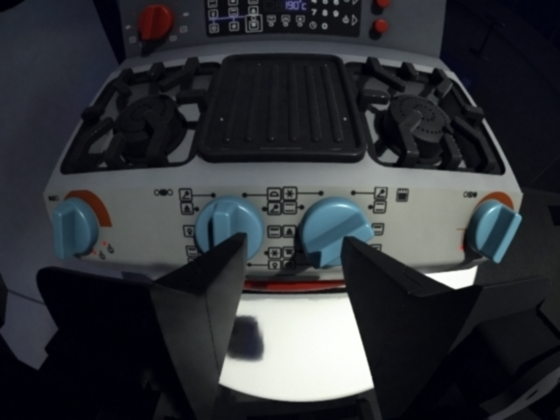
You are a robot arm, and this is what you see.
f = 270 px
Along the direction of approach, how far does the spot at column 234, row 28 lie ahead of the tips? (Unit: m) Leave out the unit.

0.183

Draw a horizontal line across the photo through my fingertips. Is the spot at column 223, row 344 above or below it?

below

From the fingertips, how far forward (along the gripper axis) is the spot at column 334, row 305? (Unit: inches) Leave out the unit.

10.4

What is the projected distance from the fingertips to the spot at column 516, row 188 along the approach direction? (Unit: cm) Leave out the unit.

4.6

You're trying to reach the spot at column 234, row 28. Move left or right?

left

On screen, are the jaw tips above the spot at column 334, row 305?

yes

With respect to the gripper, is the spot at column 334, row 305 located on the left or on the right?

right

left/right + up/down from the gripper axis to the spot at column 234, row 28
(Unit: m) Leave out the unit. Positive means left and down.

[0.052, -0.143]

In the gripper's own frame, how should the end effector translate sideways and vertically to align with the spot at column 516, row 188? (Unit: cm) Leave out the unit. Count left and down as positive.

[-17.5, -1.6]

